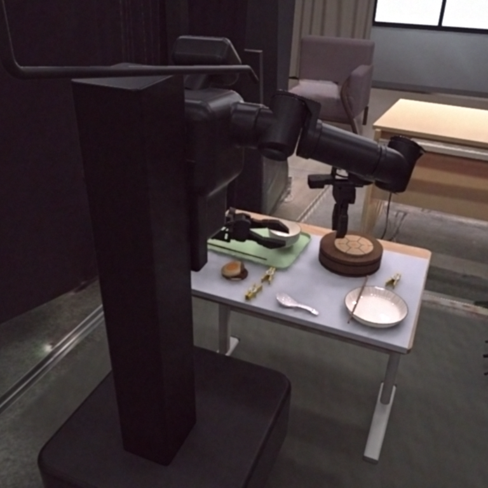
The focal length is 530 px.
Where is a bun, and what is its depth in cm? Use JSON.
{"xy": [236, 266], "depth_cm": 168.2}
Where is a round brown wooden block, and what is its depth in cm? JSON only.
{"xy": [368, 265], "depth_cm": 168.4}
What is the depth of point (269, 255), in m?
1.801
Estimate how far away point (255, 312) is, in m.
1.588
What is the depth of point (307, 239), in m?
1.900
